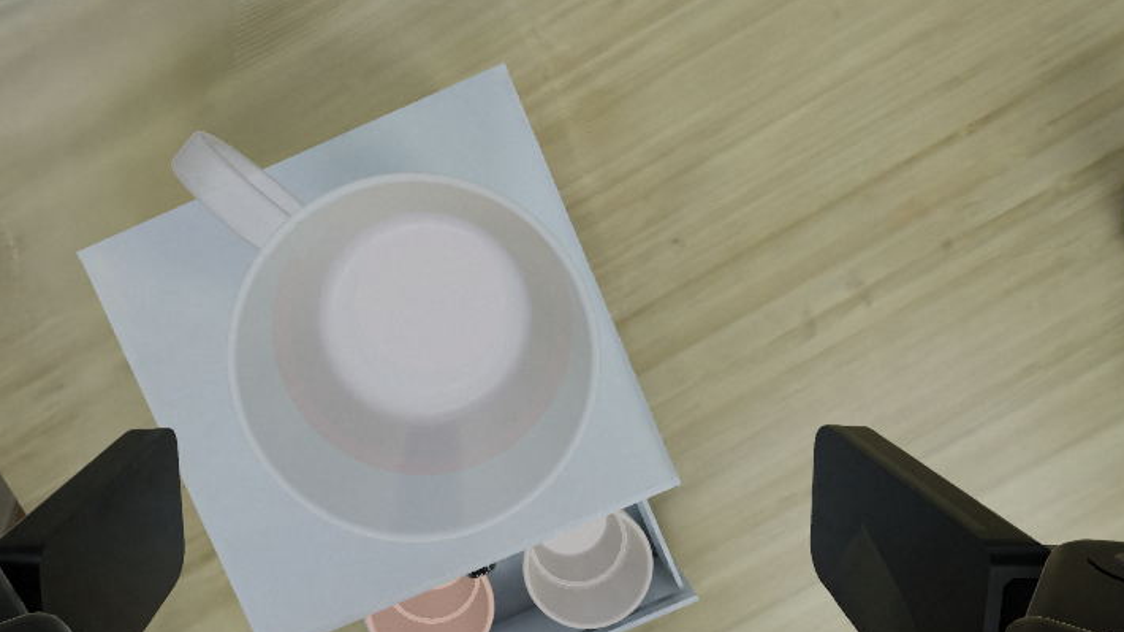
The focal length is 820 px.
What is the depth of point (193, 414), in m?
0.292
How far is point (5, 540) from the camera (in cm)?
7.7
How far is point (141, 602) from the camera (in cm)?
10.0
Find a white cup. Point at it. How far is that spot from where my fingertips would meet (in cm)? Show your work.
Where the fingertips would meet: pixel (487, 462), depth ≈ 12.7 cm
White cup: pixel (453, 309), depth ≈ 23.0 cm
Ahead = object depth - fingertip depth = 23.0 - 12.7 = 10.3 cm
Right of the fingertips ≈ -0.6 cm
Down from the fingertips ≈ -2.2 cm
Straight-line distance = sqrt(ahead^2 + right^2 + down^2) = sqrt(10.3^2 + (-0.6)^2 + (-2.2)^2) = 10.5 cm
